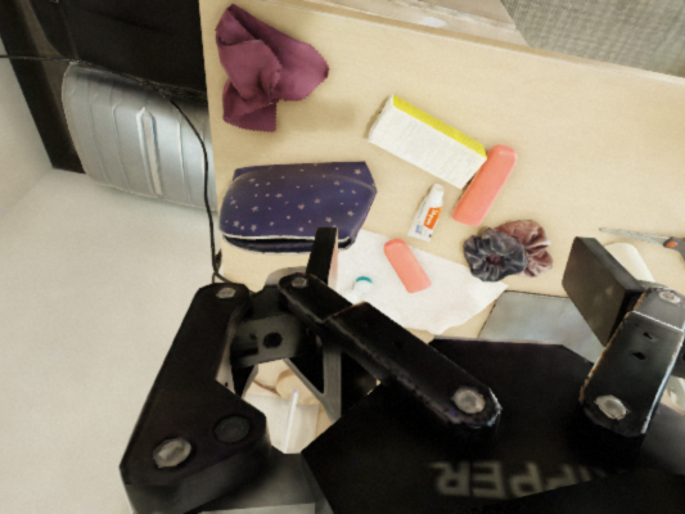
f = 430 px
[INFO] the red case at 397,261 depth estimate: 64 centimetres
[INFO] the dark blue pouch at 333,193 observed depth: 51 centimetres
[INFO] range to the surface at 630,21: 107 centimetres
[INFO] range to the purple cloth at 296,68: 47 centimetres
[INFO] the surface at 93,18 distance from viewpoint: 97 centimetres
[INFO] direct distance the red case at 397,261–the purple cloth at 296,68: 30 centimetres
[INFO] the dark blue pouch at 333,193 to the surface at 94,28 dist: 85 centimetres
